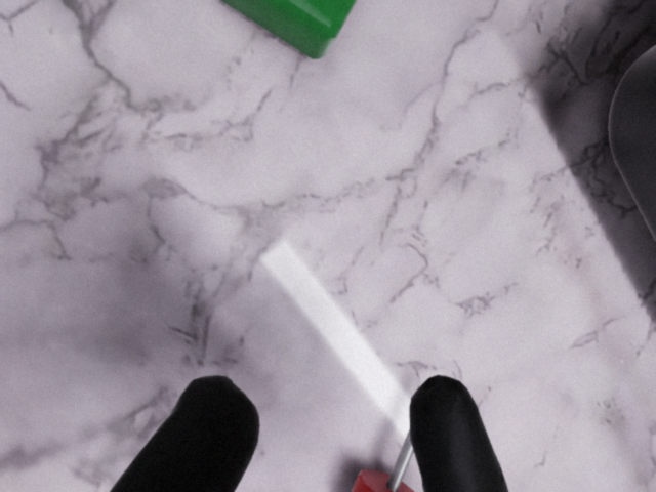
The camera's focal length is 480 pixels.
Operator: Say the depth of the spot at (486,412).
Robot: approx. 0.23 metres
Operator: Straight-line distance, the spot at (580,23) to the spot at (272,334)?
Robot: approx. 0.21 metres
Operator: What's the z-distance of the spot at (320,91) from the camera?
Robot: approx. 0.21 metres
